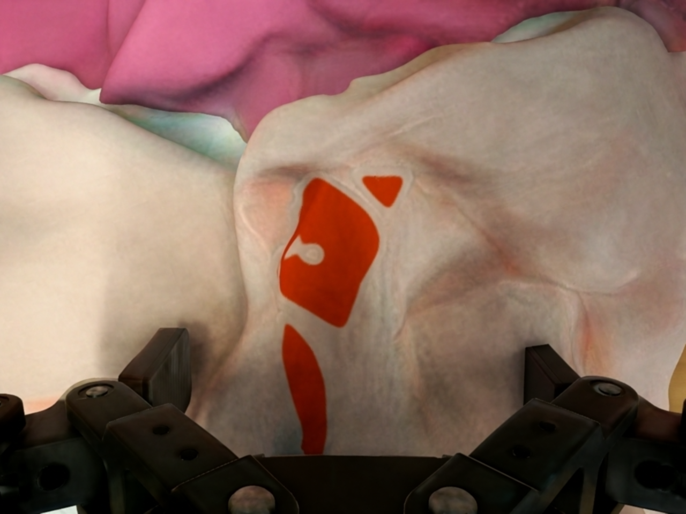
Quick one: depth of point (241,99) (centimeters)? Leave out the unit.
20.4
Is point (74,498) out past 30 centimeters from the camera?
no
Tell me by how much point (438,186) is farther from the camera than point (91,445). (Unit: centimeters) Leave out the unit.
3.6
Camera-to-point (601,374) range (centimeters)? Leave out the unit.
18.4
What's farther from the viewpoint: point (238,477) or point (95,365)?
point (95,365)
